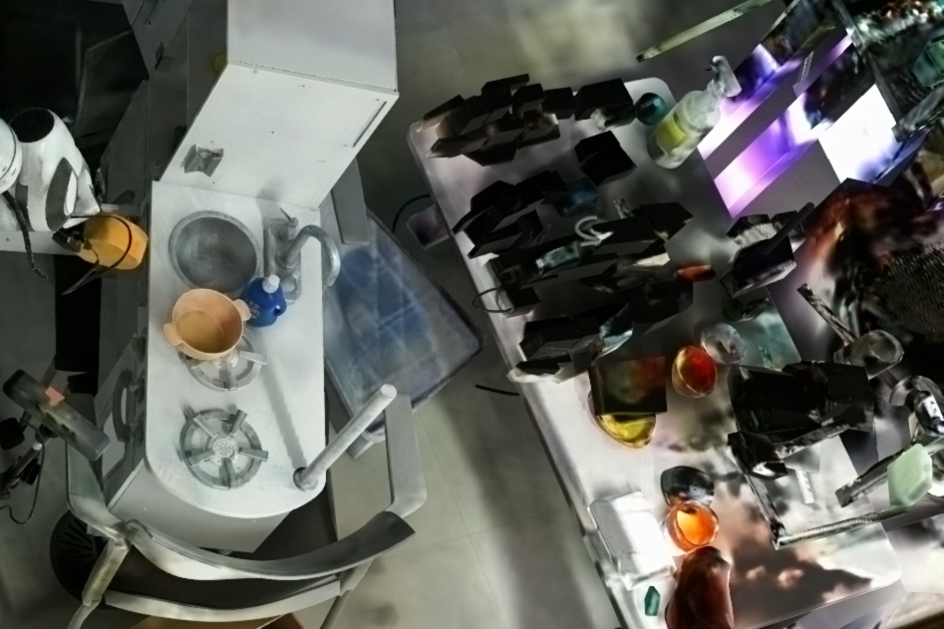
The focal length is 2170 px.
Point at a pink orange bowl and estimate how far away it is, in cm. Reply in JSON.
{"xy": [215, 328], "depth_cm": 351.8}
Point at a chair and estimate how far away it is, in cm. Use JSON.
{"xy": [152, 574], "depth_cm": 379.5}
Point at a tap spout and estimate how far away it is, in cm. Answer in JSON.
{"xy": [336, 261], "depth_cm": 351.7}
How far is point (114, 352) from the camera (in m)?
3.900
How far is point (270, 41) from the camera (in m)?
3.387
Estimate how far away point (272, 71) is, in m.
3.361
